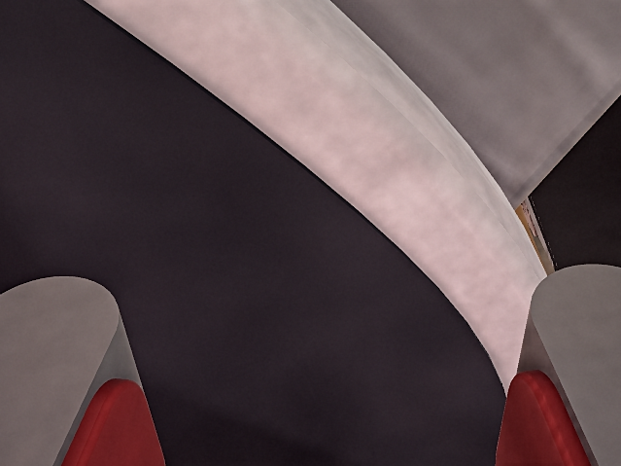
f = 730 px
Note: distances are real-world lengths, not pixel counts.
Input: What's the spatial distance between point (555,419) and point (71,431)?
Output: Best guess: 5.2 centimeters.
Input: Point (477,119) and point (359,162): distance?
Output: approx 6.4 centimeters
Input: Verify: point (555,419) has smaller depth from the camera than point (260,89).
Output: yes
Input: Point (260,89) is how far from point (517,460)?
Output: Straight line: 9.1 centimeters.
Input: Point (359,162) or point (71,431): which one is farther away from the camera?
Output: I think point (359,162).
